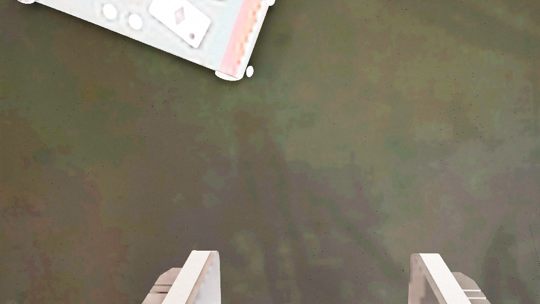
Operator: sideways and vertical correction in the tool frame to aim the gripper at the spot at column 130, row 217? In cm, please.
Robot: 11.3 to the left and 4.5 down
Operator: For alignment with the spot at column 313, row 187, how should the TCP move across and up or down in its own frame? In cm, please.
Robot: 0.2 to the right and 2.3 down
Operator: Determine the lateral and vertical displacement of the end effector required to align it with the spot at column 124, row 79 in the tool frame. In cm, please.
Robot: 11.4 to the left and 4.1 up
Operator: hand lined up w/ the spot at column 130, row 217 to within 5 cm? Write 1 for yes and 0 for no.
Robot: 0
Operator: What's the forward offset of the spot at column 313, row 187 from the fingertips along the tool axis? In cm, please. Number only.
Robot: 19.1
